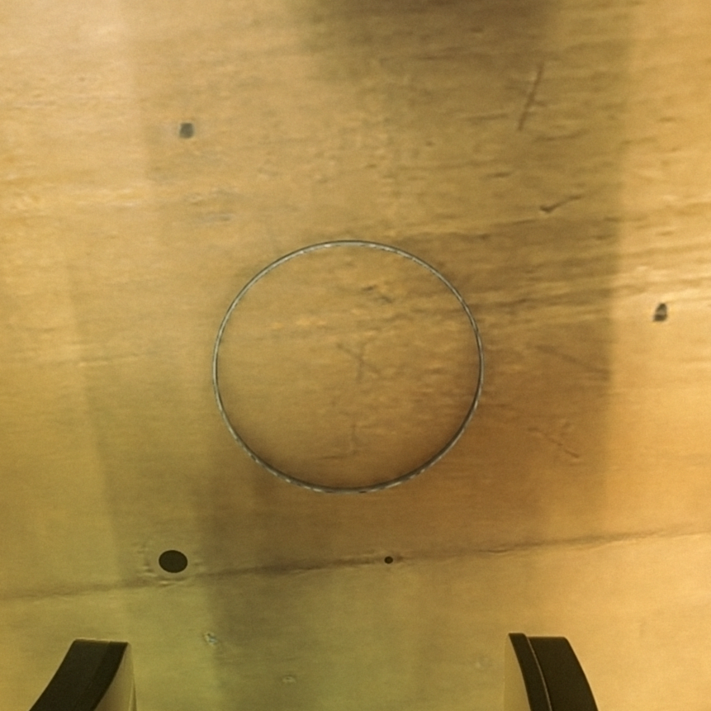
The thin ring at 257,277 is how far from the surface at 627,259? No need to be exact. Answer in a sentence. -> They're about 0.11 m apart.
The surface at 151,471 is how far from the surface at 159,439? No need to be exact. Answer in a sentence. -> They're about 0.01 m apart.
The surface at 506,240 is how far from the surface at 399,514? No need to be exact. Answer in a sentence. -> They're about 0.09 m apart.
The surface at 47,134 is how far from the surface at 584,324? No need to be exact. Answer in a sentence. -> They're about 0.16 m apart.
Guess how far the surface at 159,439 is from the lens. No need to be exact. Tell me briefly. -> Roughly 0.25 m.
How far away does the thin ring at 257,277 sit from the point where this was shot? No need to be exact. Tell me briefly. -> Looks like 0.23 m.
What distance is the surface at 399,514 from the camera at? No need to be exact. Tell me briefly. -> 0.26 m or so.
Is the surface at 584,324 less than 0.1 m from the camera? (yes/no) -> no
